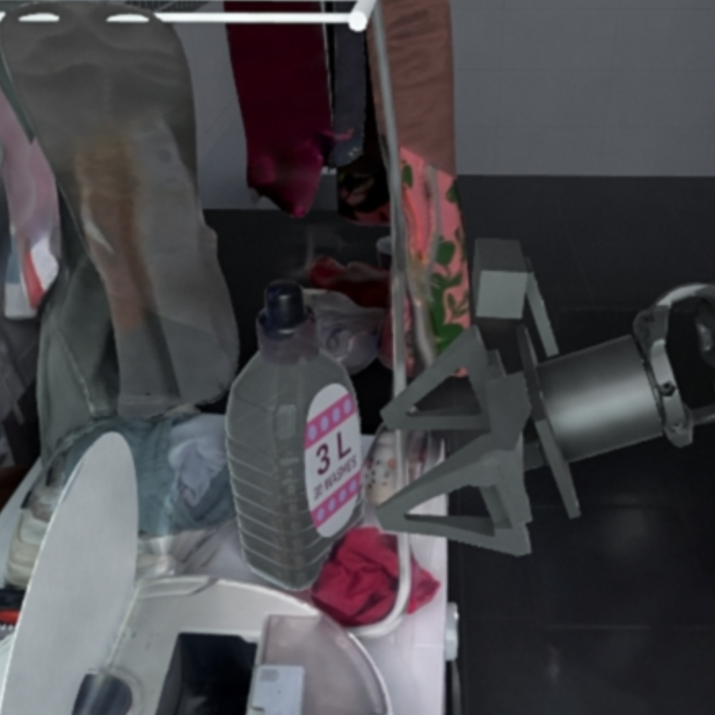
Between the grey plastic bottle @ column 291, row 448 and the white robot vacuum @ column 105, row 673, the one lying at greater depth is the grey plastic bottle.
The spot at column 299, row 697 is at a depth of 67.2cm.
From where the picture was taken, the spot at column 33, row 513 is about 94.7cm away.
The distance between the lens and the spot at column 119, row 149 is 75.2cm.
Measured point to point, the white robot vacuum @ column 105, row 673 and the grey plastic bottle @ column 291, row 448 are 25.2cm apart.
The camera depth at the spot at column 139, row 31 is 67.5cm.
